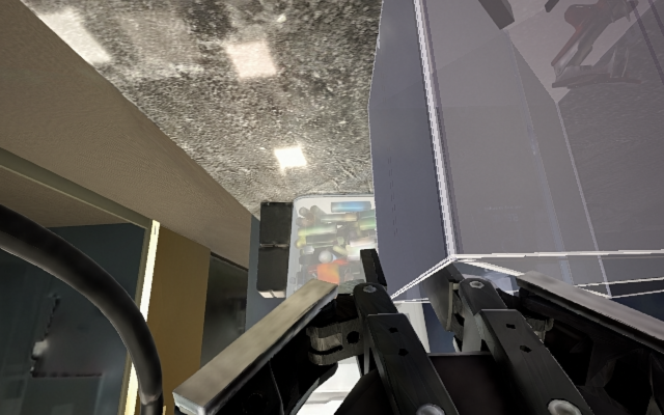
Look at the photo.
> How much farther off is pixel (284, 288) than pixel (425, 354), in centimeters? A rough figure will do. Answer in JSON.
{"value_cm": 36}
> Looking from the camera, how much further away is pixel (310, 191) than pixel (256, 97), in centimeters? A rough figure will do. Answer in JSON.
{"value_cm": 18}
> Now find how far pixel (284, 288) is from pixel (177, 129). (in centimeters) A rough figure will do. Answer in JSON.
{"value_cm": 23}
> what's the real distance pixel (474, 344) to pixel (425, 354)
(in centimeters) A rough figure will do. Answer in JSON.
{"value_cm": 3}
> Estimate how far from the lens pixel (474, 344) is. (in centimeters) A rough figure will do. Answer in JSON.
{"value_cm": 11}
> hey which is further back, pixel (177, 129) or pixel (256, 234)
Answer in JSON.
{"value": "pixel (256, 234)"}
